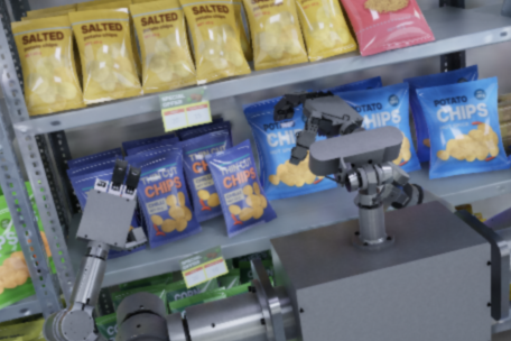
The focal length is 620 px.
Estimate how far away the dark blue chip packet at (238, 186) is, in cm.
149.0
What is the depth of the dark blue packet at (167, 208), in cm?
146.8
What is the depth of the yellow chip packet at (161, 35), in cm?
135.8
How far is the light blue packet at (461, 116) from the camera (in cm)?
160.2
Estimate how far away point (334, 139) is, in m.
0.998
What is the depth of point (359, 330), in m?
0.965
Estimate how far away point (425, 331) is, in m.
0.993
